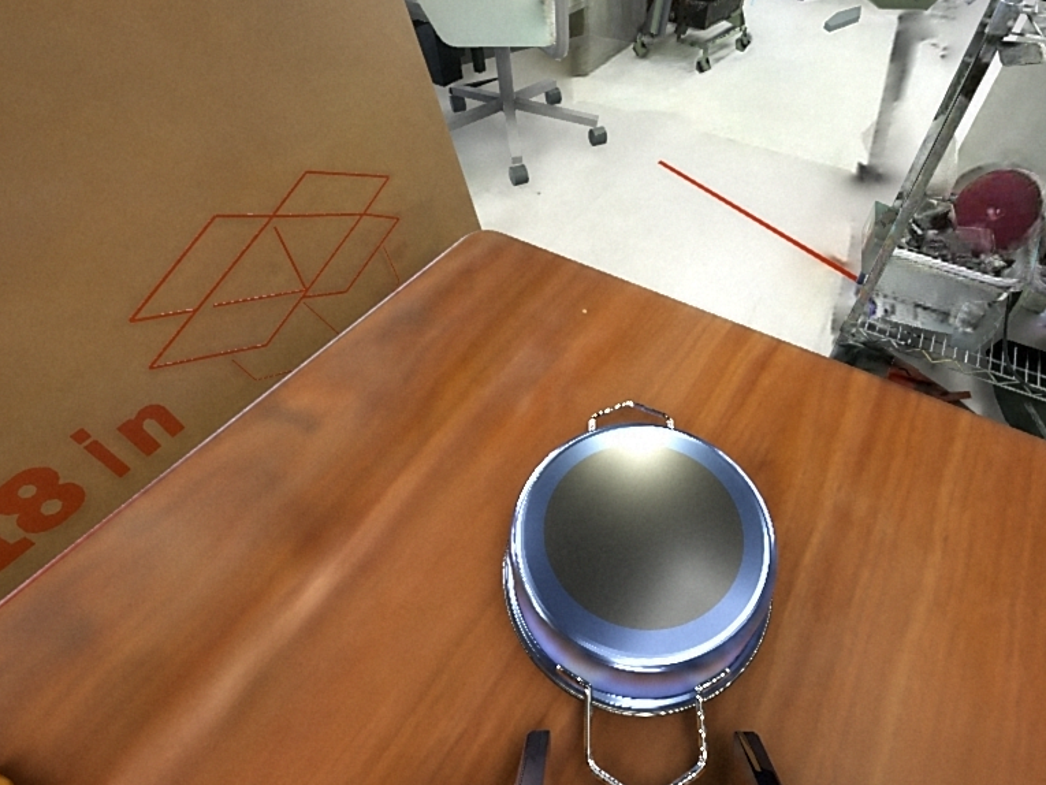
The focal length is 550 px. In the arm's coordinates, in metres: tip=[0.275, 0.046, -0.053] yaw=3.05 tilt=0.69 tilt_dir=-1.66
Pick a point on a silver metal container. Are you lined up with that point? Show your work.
Silver metal container: pixel (689, 599)
Spot straight below the gripper: (639, 759)
Error right in the image ≈ 0.015 m
Error up in the image ≈ 0.036 m
Image right, in the arm's axes = (cos(yaw), sin(yaw)) = (cos(3.05), sin(3.05)) = (-0.996, 0.091)
Image up, in the arm's axes = (-sin(yaw), cos(yaw)) = (-0.091, -0.996)
Move = error right × image right + error up × image up = 0.015 × (-0.996, 0.091) + 0.036 × (-0.091, -0.996) = (-0.018, -0.034) m
Target = tip + move = (0.275, 0.046) + (-0.018, -0.034) = (0.257, 0.012) m
Length of the move = √((-0.018)² + (-0.034)²) = 0.038 m
Lined up (within 0.02 m)? 0.038 ≥ 0.02, so no
